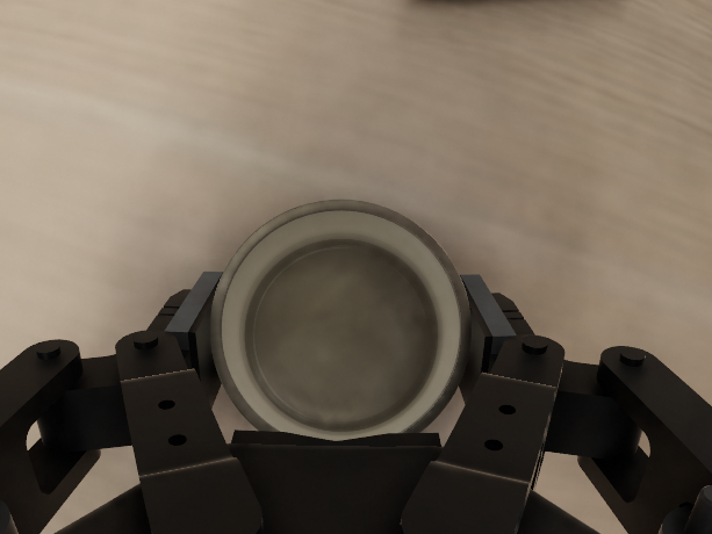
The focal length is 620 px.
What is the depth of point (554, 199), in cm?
17.8
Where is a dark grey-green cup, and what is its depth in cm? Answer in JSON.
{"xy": [288, 310], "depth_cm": 16.2}
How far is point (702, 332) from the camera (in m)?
0.17
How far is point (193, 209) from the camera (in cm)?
17.4
